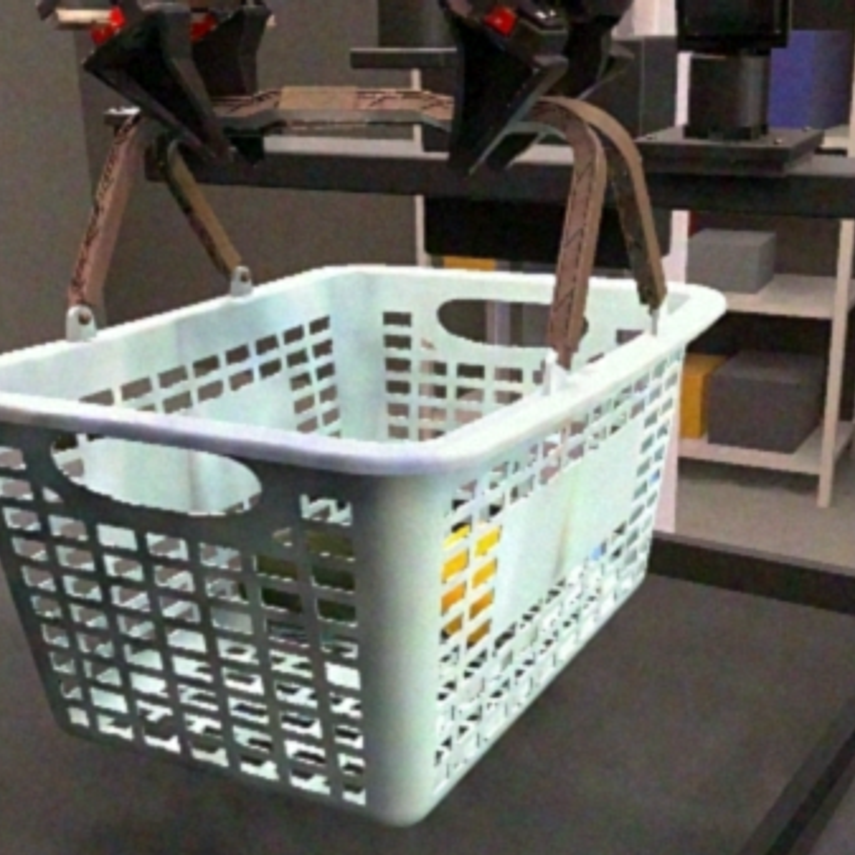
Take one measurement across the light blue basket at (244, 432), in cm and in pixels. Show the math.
Physical size ~ 35.8 cm
Edges: (93, 208), (585, 643)
Size in pixels = sqrt((585 - 93)**2 + (643 - 208)**2) = 657 px
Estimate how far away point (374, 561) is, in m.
0.51
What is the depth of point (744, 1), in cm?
88.6
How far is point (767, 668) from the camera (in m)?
0.83
